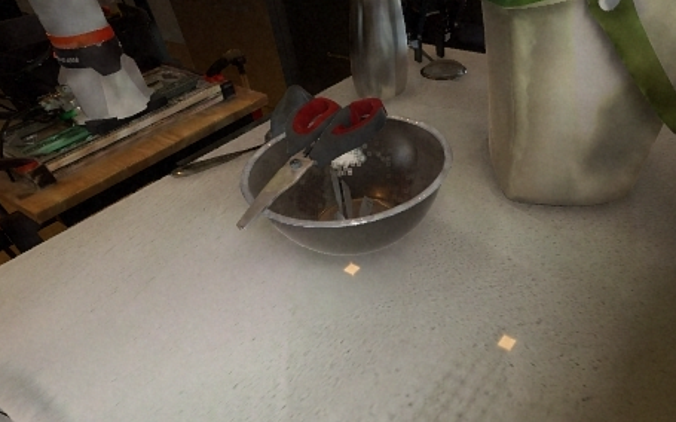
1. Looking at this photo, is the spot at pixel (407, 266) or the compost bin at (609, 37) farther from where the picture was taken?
The spot at pixel (407, 266).
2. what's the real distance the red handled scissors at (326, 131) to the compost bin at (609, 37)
25.5 centimeters.
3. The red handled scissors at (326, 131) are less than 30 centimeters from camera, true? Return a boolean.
False
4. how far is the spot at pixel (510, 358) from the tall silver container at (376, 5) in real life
52.2 centimeters.
